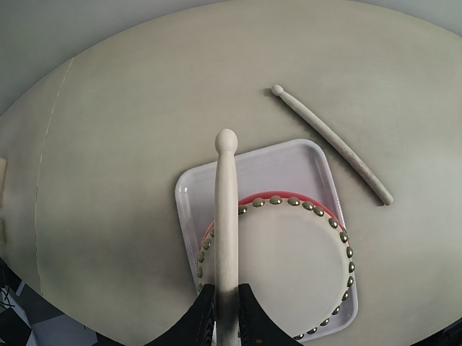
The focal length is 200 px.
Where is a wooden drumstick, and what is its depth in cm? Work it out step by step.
Position in the image: (224, 189)
Edges: (214, 237), (238, 237)
Size in pixels = 238 - 214 = 24 px
True size ≈ 1.4 cm
Depth = focal length · true size / size in pixels = 200 · 1.4 / 24 = 11.7 cm
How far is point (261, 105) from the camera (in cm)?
27.0
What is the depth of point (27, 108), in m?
0.453
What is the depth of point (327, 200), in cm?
22.3
